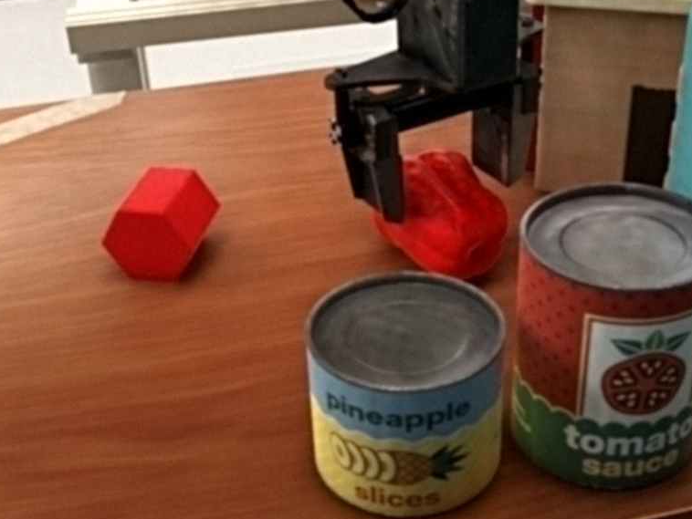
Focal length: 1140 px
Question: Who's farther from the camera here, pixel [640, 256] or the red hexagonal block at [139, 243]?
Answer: The red hexagonal block at [139, 243]

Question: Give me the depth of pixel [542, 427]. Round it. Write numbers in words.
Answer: Thirty-nine centimetres

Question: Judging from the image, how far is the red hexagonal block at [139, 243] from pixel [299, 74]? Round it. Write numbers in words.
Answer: Twenty-three centimetres

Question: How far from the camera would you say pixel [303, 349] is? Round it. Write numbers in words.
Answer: Forty-six centimetres

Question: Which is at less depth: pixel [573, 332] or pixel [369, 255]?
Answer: Pixel [573, 332]

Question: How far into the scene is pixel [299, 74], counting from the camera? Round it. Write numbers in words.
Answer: Sixty-nine centimetres

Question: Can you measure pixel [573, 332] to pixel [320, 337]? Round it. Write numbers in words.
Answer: Eight centimetres

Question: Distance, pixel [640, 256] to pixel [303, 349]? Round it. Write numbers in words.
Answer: Fifteen centimetres

